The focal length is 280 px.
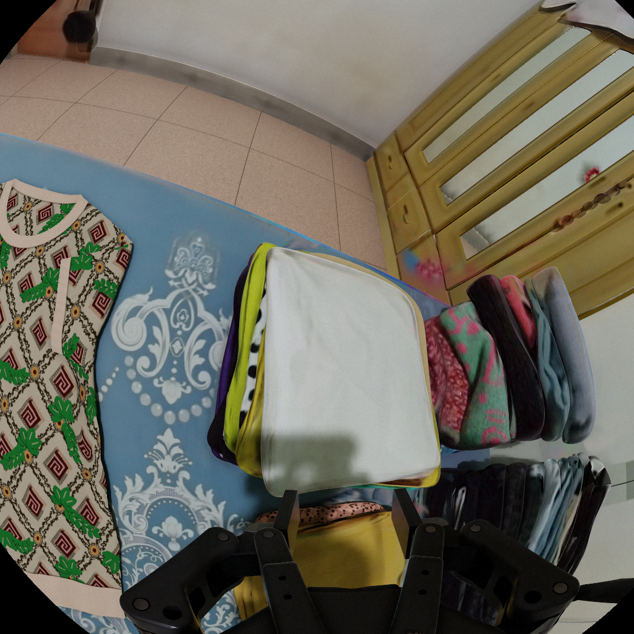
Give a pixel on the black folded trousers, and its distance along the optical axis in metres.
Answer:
[492,495], 0.365 metres

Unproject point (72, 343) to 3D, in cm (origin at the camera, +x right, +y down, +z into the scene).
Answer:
(-32.0, 3.8, 27.5)

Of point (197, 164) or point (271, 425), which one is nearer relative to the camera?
point (271, 425)

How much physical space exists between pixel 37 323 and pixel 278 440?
0.356 meters

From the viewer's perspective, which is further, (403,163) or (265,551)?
(403,163)

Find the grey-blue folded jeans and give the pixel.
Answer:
(559, 476)

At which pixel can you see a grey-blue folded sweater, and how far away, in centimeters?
[555, 360], 37.4 centimeters

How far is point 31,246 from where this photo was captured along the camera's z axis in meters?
0.263

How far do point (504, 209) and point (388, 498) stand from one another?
0.985 meters

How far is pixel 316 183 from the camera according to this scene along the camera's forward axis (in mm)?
1376

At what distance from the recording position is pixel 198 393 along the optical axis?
35.8 cm

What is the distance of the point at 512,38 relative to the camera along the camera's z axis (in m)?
0.678

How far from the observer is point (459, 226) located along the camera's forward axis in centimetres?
101.0

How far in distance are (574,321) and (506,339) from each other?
145mm

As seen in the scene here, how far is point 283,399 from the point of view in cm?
28.1

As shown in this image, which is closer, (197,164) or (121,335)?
(121,335)

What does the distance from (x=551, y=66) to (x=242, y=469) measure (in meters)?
1.619

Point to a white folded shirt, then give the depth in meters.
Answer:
[369,397], 0.327 meters

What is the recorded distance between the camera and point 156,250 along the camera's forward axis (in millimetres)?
389

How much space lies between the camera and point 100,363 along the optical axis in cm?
29.7

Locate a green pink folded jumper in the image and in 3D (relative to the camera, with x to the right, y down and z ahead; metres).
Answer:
(485,420), at (0.292, 0.186, 0.416)

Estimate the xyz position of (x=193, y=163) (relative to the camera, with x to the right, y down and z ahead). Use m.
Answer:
(-0.541, -0.644, 1.011)
